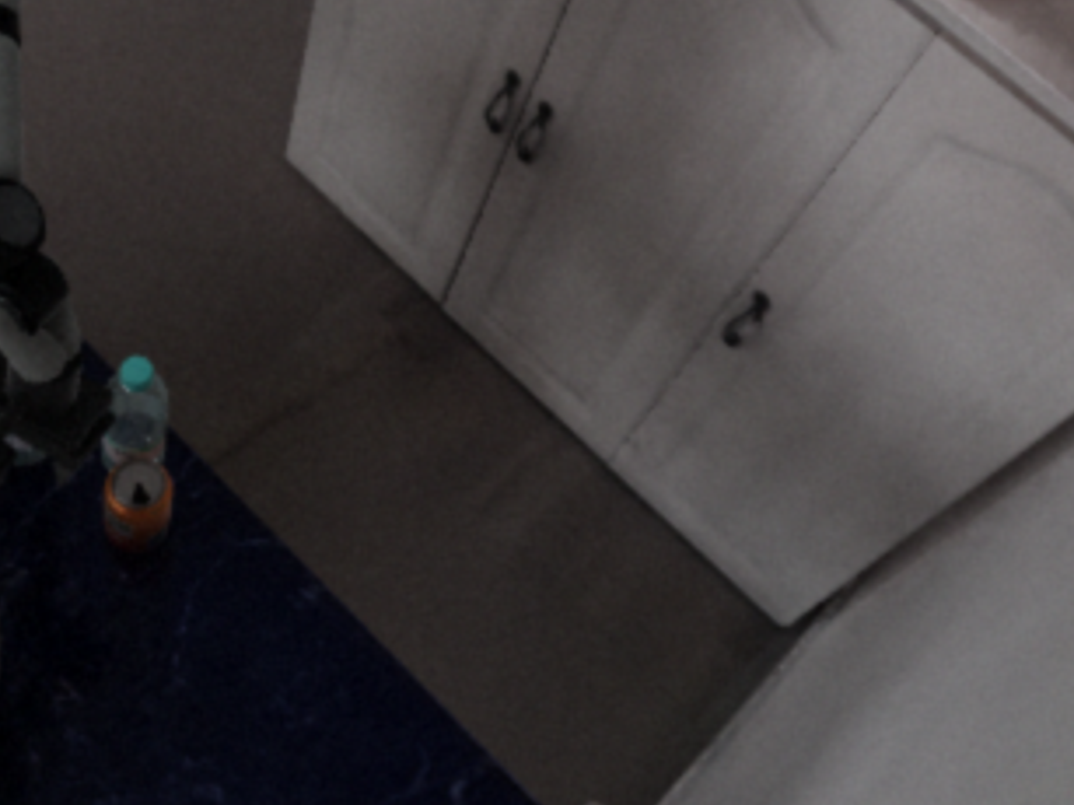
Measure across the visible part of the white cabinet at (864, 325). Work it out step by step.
True size ≈ 38.7 cm
Edge pixels: (773, 252), (1022, 451)
Apparent size = √((1022 − 773)² + (451 − 252)²) = 319 px
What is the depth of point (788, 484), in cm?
224.8
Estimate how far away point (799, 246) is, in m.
1.921
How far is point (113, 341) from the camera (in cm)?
253.2
